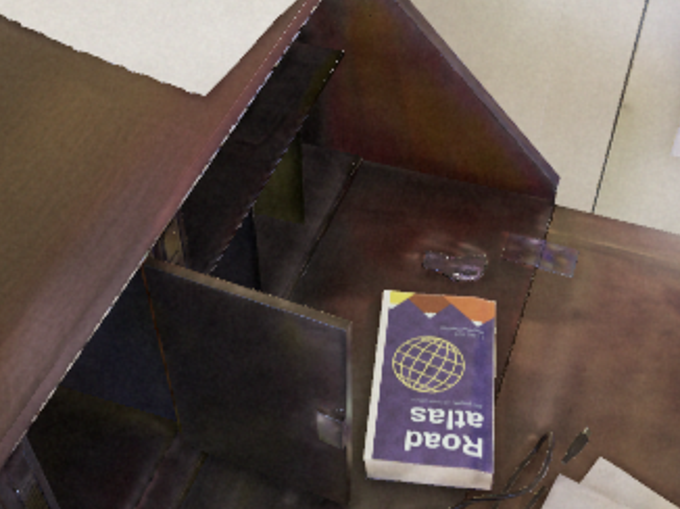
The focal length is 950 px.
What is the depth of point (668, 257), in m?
0.961
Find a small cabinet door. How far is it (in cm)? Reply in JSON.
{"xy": [232, 341], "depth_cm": 66.6}
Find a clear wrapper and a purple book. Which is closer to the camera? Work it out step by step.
Clear wrapper: at (443, 265), depth ≈ 94.7 cm
Purple book: at (447, 422), depth ≈ 79.4 cm
Depths: 79.4 < 94.7
Answer: purple book
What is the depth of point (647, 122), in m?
1.426
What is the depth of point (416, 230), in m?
0.989
